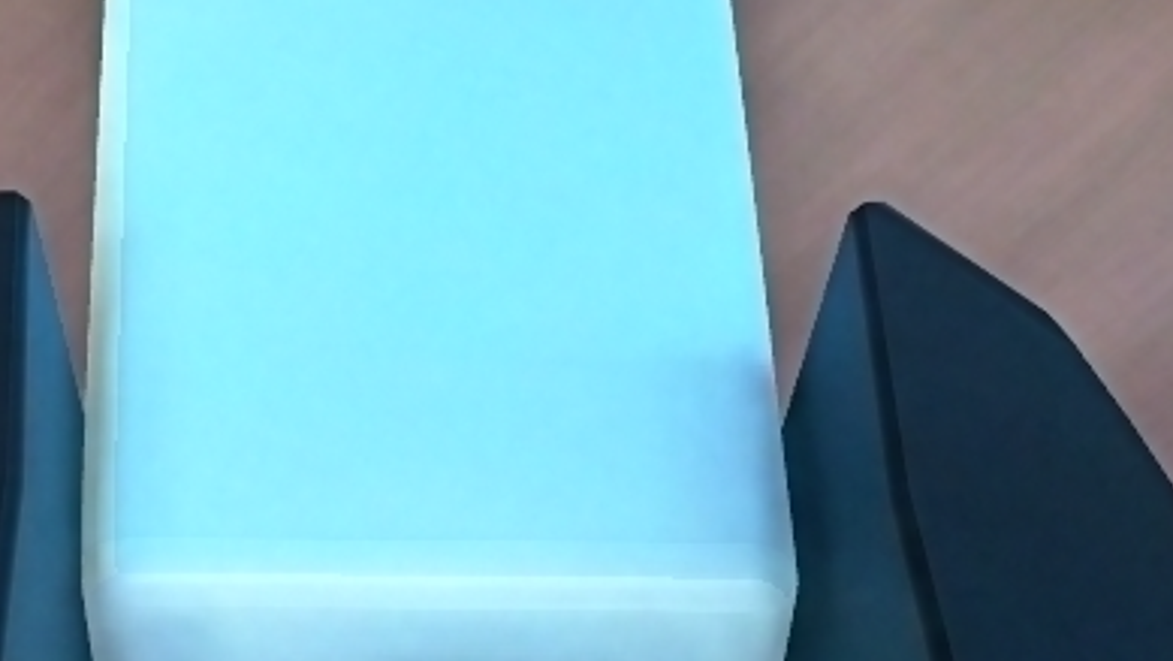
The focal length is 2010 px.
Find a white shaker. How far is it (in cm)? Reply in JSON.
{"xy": [556, 402], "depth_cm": 8.6}
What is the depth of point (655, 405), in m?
0.086
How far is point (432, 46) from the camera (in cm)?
10.6
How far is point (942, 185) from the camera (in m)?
0.151
